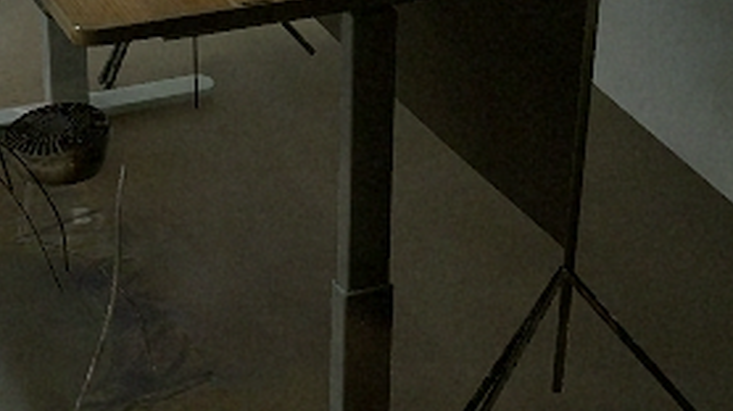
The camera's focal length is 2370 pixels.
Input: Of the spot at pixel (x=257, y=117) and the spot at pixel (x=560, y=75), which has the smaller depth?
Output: spot at pixel (x=560, y=75)
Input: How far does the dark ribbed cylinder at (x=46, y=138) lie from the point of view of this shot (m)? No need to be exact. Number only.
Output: 4.5
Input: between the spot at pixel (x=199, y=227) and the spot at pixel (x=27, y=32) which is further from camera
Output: spot at pixel (x=27, y=32)
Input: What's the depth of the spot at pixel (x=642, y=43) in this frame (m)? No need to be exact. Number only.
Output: 4.7
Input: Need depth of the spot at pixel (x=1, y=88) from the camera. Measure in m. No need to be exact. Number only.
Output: 4.9
